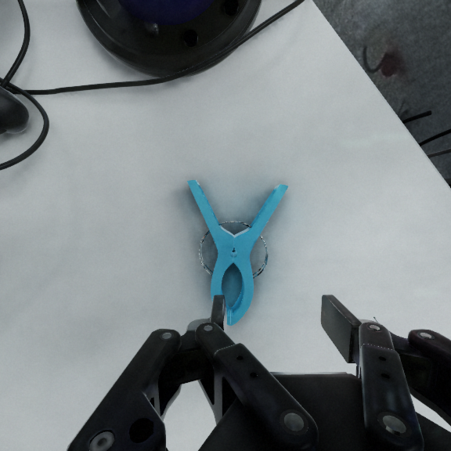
Query: If the end effector should aim straight at the blue plastic clamp at (247, 238), what in-plane move is needed? Use centimetres. Round it.
Result: 1 cm to the left, 4 cm up.
Query: Aligning with point (360, 144). Lateral correction? Vertical correction? Use centimetres. Round it.
Result: 9 cm to the right, 12 cm up.
Query: Forward distance along the approach axis, fingertips to the blue plastic clamp at (247, 238)? Use centimetres. Round it.
Result: 4 cm.
Query: Forward gap along the approach axis between gripper tips and point (360, 144)? Use centimetres. Round it.
Result: 6 cm.
